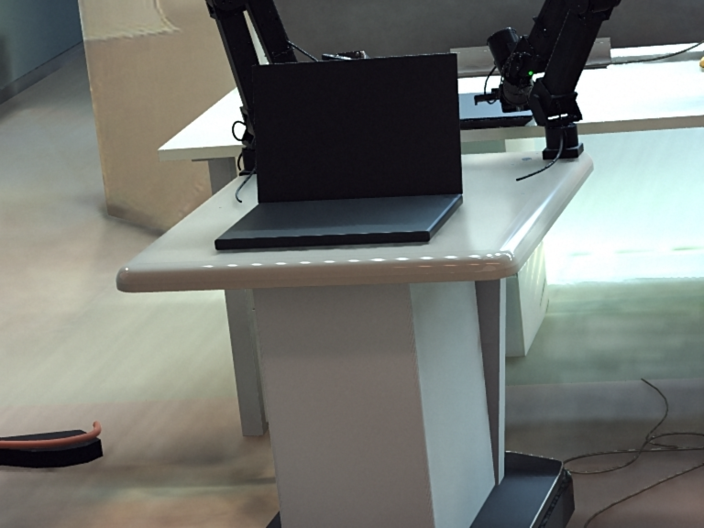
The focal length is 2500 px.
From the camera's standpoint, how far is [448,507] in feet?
14.533

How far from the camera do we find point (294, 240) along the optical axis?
4233 millimetres

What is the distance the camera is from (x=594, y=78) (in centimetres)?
542.8

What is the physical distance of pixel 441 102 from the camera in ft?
14.459

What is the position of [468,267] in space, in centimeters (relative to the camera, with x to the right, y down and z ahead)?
(18.9, 0.5, 405.4)

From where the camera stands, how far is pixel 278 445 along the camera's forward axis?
436.7cm

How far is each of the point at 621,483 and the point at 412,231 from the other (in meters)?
1.157

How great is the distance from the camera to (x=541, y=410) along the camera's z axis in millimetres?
5635

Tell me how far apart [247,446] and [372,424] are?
4.390 feet

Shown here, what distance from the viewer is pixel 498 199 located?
174.02 inches

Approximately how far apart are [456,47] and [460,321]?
51.08 inches

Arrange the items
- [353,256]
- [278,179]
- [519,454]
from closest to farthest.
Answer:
[353,256] → [278,179] → [519,454]

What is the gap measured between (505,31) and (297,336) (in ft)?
2.750

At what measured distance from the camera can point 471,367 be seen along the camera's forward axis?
463.2 cm

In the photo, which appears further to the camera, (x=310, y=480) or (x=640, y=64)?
(x=640, y=64)

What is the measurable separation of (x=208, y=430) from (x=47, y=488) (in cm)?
44.7

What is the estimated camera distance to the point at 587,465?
524.7 centimetres

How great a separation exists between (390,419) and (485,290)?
1.576ft

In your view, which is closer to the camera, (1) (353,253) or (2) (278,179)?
(1) (353,253)

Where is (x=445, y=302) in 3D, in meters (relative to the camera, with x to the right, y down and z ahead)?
(0.166, 0.068, 4.458)

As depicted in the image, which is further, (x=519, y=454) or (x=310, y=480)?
(x=519, y=454)

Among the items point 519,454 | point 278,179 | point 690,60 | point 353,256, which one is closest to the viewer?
point 353,256

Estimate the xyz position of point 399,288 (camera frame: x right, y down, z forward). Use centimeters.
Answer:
(8.0, 4.1, 422.8)
